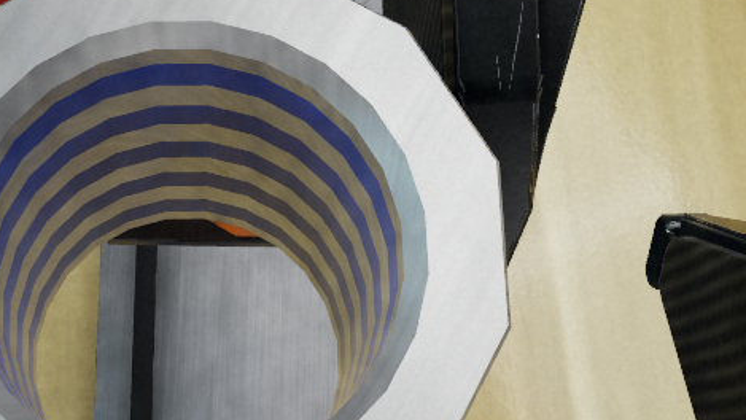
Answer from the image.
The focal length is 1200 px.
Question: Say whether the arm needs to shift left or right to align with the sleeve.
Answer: left

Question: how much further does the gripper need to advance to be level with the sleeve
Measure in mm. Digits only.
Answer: 15

